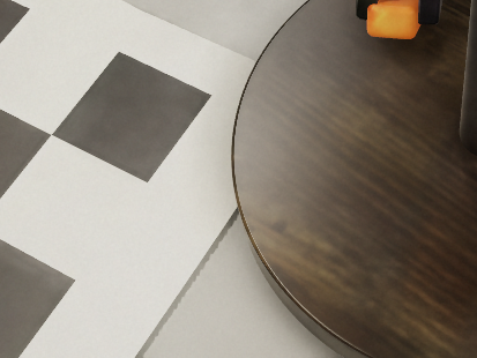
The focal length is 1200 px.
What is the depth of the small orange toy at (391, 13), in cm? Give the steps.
Actual size ~ 1.7 cm
Edge pixels: (367, 13), (417, 13)
Apparent size = 417 - 367 = 50 px
Distance from the camera = focal length * actual size / apparent size = 1200 * 1.7 / 50 = 40.8 cm
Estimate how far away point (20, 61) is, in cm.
43.2
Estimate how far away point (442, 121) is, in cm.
39.4
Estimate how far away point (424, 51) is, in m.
0.410
